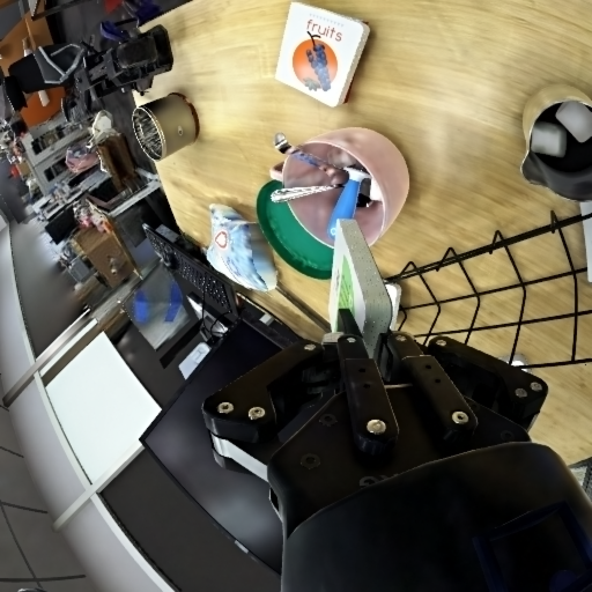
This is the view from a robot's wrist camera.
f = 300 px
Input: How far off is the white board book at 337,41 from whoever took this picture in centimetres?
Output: 21 cm
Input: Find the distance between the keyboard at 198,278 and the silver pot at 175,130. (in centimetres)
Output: 46 cm
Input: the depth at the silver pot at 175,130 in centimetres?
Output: 43 cm
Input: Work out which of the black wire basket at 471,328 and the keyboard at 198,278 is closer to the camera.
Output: The black wire basket
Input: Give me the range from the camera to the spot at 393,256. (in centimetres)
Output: 39 cm
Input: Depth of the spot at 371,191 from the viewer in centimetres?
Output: 29 cm
